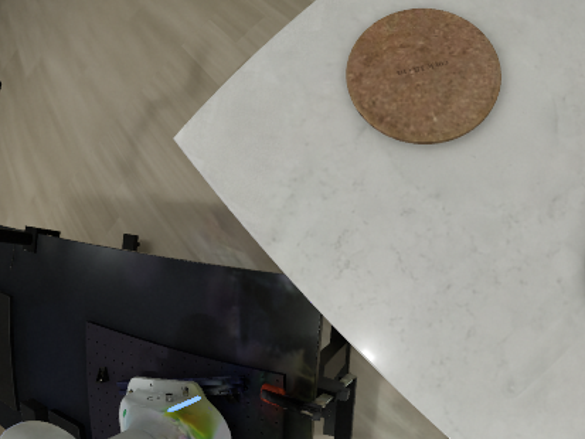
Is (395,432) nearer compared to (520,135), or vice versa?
(520,135)

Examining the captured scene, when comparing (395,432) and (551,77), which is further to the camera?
(395,432)

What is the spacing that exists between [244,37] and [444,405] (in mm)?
1682

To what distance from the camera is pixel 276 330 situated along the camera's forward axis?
61.1 cm

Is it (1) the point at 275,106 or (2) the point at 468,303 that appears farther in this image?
(1) the point at 275,106

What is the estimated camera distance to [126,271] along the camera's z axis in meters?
0.726

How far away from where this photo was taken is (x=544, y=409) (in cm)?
33.4

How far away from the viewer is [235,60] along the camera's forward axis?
5.394ft

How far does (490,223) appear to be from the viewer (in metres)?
0.381

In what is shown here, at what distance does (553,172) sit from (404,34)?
24.2 centimetres

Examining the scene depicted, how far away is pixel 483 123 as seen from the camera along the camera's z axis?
1.298 feet

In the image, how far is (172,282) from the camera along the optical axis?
686 millimetres

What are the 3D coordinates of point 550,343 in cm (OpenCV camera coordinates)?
(27.1, 13.8, 34.3)

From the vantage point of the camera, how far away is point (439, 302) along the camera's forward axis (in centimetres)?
38.9

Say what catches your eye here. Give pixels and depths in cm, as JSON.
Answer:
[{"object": "cork trivet", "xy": [458, 80], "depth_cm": 40.0}]

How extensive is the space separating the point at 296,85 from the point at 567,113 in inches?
13.09

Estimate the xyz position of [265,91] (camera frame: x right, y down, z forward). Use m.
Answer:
(-0.038, -0.162, 0.486)

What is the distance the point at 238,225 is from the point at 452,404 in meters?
1.231
